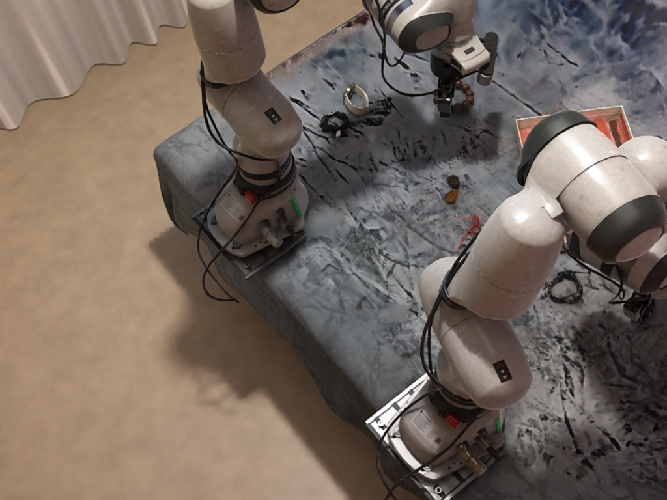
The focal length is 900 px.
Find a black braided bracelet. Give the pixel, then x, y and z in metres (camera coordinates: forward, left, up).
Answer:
(571,298), at (1.792, -0.473, -0.096)

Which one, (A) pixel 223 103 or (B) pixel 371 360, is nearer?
(A) pixel 223 103

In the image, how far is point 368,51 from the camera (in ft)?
7.195

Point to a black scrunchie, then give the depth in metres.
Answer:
[342, 116], 2.088 metres

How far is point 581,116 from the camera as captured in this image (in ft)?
3.840

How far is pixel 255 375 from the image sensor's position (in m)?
2.333

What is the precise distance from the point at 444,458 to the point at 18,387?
1287 millimetres

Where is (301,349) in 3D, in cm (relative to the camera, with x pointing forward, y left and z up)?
(198.7, 7.1, -22.0)

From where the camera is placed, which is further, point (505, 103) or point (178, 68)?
point (178, 68)

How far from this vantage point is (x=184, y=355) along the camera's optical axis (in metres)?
2.381

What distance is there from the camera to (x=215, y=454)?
7.334 feet

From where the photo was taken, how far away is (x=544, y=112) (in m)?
2.058

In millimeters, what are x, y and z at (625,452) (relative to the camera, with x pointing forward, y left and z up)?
(1638, -531, -367)

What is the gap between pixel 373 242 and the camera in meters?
1.919

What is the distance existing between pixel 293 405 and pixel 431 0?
1.101 m

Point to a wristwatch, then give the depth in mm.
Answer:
(365,101), 2096 mm

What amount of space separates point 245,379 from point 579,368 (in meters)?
0.924

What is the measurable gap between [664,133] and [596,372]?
60.5 centimetres

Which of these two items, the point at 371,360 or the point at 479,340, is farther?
the point at 371,360

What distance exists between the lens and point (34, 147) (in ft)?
9.168
